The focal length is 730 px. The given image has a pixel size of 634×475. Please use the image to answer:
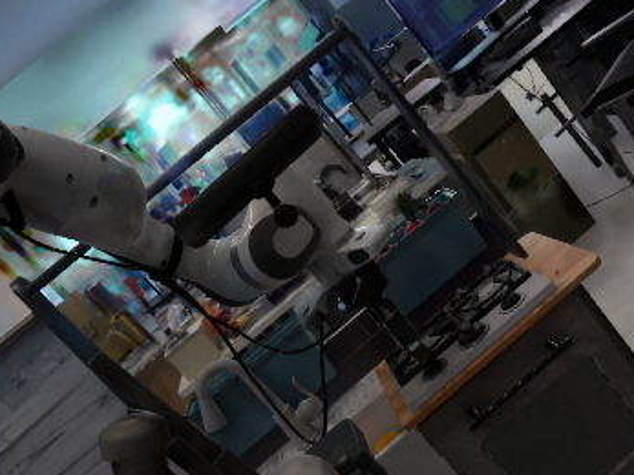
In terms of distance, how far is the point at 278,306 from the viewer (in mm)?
2385

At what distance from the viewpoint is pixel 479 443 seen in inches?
43.01

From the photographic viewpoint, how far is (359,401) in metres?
1.267

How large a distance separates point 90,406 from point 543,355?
0.753 m

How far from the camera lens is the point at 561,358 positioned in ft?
3.547

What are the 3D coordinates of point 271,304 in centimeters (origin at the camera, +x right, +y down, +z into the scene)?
(-14.8, 22.7, 249.9)

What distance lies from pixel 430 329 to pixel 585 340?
278 mm

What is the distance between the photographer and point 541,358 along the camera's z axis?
1.080m

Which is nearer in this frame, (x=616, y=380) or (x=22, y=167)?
(x=22, y=167)

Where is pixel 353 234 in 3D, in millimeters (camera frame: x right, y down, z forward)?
(53, -3, 1039)

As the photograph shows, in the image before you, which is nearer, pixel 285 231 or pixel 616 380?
pixel 285 231

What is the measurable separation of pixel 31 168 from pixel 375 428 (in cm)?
69.7

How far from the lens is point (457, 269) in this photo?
4.234ft

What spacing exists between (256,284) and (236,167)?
308 mm

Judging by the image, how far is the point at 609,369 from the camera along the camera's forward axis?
3.574 ft

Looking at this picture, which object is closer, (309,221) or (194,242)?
(194,242)

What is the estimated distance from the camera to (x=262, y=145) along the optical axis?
0.702m

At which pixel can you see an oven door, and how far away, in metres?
[554,426], 1.109 metres
